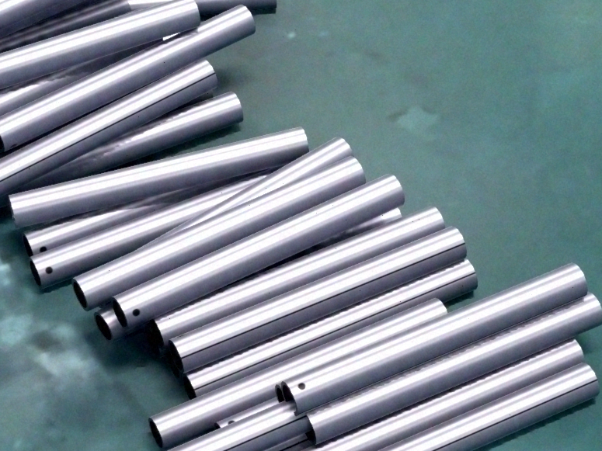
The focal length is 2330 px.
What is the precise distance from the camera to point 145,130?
111.0 centimetres

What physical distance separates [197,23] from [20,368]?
193 millimetres

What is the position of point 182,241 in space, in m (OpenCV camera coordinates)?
(-0.052, 0.007, 1.014)

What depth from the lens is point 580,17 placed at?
1183 millimetres

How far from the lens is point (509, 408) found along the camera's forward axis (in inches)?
38.68

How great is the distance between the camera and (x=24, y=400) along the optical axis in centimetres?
101.7

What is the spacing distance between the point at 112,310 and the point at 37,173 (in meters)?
0.101

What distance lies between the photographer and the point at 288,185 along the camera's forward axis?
1.035 m

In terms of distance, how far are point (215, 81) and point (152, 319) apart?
6.07 inches

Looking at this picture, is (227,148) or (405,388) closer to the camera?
(405,388)

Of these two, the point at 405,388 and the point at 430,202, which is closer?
the point at 405,388

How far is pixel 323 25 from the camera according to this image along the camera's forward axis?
1.186 metres

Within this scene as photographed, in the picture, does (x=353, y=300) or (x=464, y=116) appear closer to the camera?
(x=353, y=300)

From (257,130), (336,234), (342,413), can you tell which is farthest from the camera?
(257,130)

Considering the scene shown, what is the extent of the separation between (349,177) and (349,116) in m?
0.101

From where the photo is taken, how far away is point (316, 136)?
1.128m

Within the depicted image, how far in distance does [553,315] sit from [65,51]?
0.262 m

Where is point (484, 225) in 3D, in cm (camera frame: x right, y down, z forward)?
(8.5, 0.0, 108.1)

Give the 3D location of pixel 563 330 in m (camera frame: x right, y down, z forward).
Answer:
(0.112, 0.045, 0.999)

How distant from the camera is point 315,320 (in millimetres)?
1023

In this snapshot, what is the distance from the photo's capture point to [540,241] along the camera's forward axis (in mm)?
1072

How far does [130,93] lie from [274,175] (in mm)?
98

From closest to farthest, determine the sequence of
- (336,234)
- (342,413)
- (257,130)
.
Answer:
(342,413)
(336,234)
(257,130)
